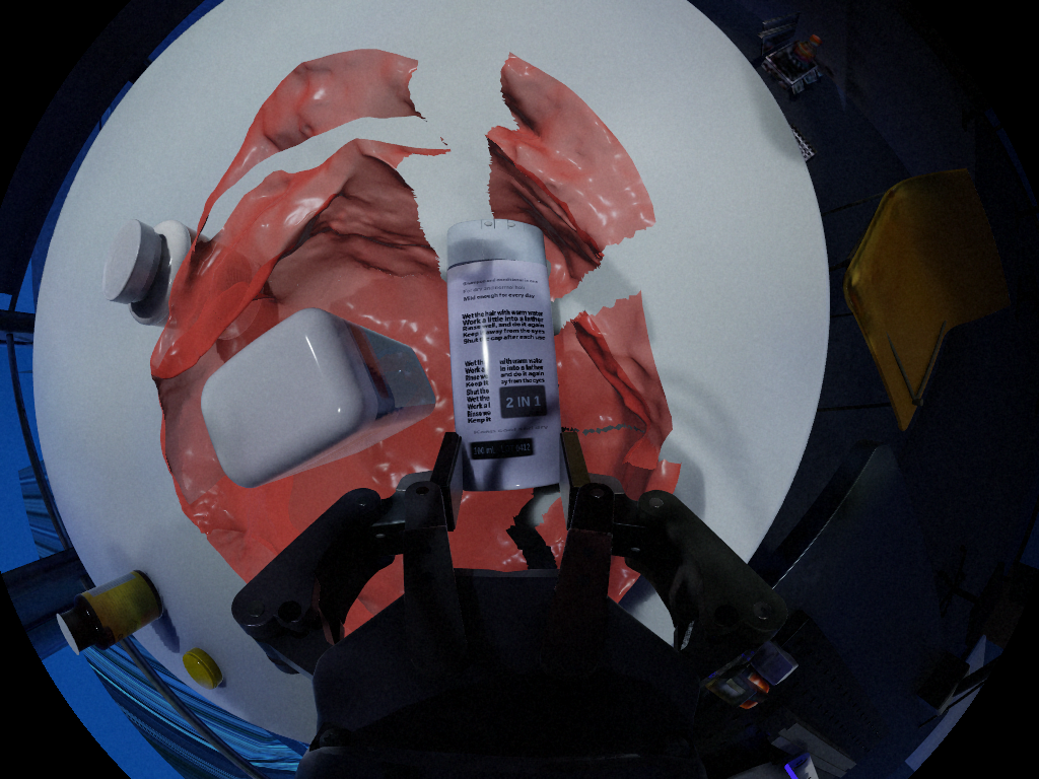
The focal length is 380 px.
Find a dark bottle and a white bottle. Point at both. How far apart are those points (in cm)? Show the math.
Dark bottle: at (143, 588), depth ≈ 17.6 cm
White bottle: at (479, 301), depth ≈ 15.4 cm
Gap in the image plane ≈ 37.0 cm
Depth gap = 17.6 − 15.4 = 2.2 cm
Distance = √(gap in the image plane² + depth gap²) = √(37.0² + 2.2²) = 37.1 cm
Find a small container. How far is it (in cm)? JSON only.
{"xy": [326, 413], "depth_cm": 9.0}
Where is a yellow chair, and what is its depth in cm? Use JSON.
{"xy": [901, 312], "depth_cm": 52.7}
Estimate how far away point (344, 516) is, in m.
0.10
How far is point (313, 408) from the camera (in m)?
0.09
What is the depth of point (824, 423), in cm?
122.4
